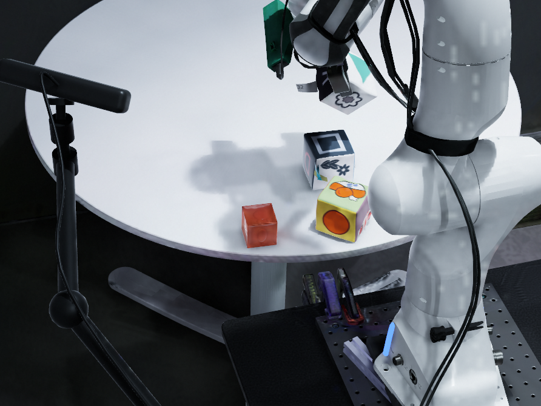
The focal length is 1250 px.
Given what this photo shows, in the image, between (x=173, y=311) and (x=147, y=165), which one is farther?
(x=173, y=311)

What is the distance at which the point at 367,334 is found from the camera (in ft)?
6.399

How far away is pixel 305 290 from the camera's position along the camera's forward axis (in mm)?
2117

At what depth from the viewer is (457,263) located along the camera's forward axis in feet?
5.537

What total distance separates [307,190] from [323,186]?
31mm

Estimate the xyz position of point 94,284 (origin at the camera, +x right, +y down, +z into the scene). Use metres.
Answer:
(-0.446, 0.206, 3.164)

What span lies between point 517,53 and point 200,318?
117.8 centimetres

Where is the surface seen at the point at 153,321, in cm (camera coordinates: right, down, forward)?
(-28.8, 29.0, 306.9)

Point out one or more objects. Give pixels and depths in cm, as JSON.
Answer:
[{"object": "small red-orange cube toy", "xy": [259, 230], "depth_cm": 216.1}]

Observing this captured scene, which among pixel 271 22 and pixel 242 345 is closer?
pixel 242 345

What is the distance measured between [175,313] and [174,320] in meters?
0.018

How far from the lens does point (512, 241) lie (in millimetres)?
3341

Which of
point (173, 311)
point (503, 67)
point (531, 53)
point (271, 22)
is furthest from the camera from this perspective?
point (531, 53)

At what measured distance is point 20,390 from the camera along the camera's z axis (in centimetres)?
288.2

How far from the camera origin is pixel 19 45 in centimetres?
299.8

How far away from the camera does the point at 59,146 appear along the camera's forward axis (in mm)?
1499

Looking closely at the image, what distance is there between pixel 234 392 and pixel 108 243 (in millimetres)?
616

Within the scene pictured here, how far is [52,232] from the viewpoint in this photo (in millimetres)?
3314
